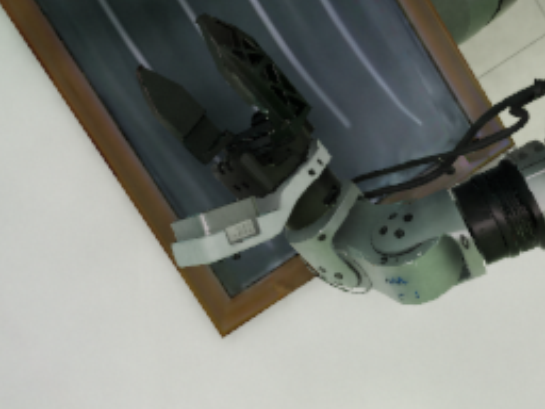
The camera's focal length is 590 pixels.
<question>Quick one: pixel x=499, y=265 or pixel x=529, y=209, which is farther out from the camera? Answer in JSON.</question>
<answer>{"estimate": "pixel x=499, y=265"}</answer>
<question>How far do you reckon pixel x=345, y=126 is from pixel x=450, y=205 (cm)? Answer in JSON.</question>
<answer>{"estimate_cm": 16.4}</answer>
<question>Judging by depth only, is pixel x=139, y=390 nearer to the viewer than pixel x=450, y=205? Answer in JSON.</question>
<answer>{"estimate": false}</answer>
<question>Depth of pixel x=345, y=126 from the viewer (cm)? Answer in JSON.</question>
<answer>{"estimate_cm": 49.6}</answer>
